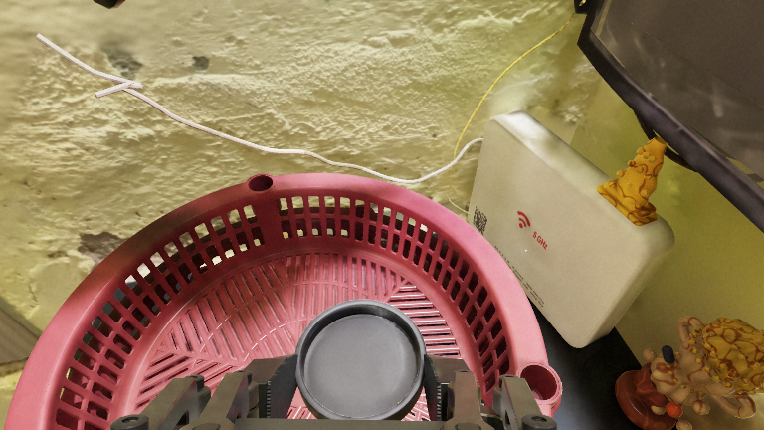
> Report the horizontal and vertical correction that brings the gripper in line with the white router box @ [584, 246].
0.188 m right / 0.045 m up
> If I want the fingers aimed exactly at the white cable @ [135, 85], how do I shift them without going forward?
0.162 m left / 0.159 m up
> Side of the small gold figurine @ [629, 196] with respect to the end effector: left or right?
right
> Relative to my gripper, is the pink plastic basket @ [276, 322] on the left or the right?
left
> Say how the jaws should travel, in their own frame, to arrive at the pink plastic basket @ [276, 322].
0.074 m left / 0.013 m down / 0.145 m forward
